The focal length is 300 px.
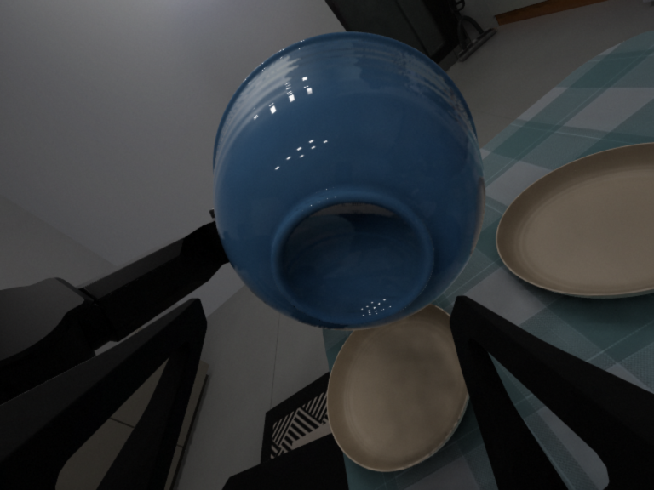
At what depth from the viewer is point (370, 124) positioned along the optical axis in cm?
11.0

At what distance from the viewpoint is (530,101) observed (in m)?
1.357

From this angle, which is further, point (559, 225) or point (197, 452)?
point (197, 452)

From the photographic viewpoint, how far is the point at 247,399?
1.395m

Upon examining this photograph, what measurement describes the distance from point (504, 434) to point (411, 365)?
31.0 cm

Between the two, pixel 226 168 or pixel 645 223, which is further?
pixel 645 223

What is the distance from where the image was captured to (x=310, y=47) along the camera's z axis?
0.494 ft

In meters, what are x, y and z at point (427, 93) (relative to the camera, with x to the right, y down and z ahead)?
(0.041, -0.063, 0.126)

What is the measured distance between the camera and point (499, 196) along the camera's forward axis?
0.467 metres

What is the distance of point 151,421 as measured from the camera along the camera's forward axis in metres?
0.088

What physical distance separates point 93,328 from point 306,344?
41.76 inches

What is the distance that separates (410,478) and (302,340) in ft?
3.695

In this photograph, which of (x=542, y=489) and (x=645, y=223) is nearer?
(x=542, y=489)

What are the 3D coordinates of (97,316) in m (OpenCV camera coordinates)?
(-0.278, 0.087, 0.368)

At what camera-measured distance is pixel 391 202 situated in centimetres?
11.0

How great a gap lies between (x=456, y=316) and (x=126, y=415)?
1695 millimetres

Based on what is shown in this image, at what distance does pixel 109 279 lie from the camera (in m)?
0.401

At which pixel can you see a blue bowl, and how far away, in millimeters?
[385,127], 111 millimeters
